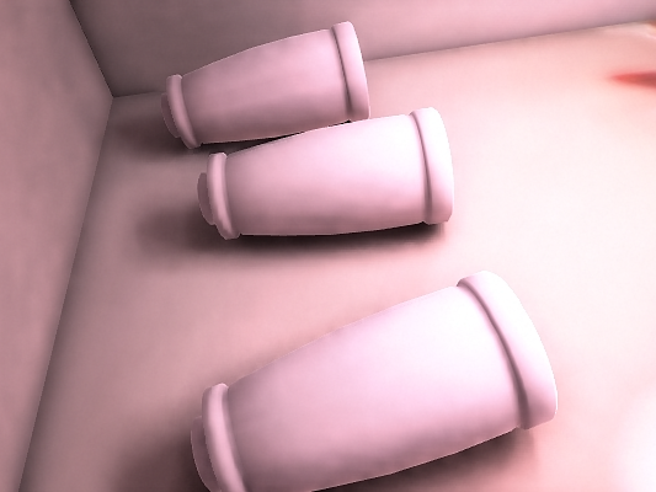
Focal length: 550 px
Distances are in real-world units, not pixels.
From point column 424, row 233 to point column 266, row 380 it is 11.3 cm.
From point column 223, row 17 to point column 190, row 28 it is 2.0 cm.
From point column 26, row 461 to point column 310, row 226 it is 13.2 cm.
